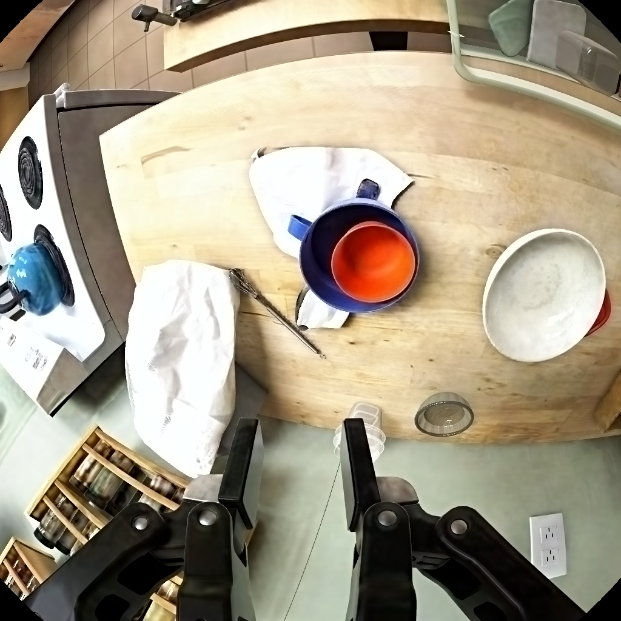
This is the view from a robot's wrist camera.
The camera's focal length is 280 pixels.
Checking the white bag @ 198,370 against the white bowl @ 565,304, the farther from the camera turns out to be the white bag.
Out of the red container @ 366,273 and the small dish @ 454,418, closest to the camera is the red container.
Judging by eye, point 364,8 is 176 millimeters from the camera.
Relative to the camera, point 144,246 sits at a depth of 375 millimeters.
The segment joining the white bag @ 198,370 and point 165,83 has a length of 1505 millimeters.
The camera is separated from the blue kettle @ 46,295 by 456 millimeters.
The range from the camera to point 110,406 is 552 millimeters.
